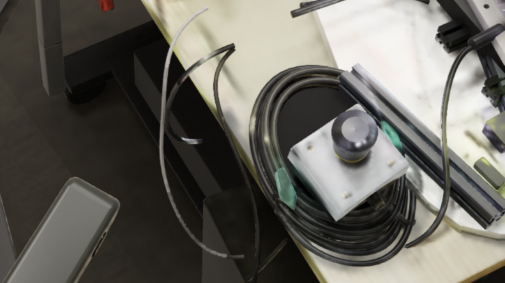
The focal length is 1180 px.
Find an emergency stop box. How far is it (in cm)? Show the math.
Pixel: (352, 171)
Opposite edges: (320, 128), (381, 207)
Span in pixels = √((381 - 320)² + (207 - 128)²) = 100 px
Physical span ≈ 9.5 cm
Depth = focal length × physical span / span in pixels = 1180 × 9.5 / 100 = 112.1 cm
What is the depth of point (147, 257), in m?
1.98
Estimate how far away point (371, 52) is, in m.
1.21
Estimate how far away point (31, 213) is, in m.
2.03
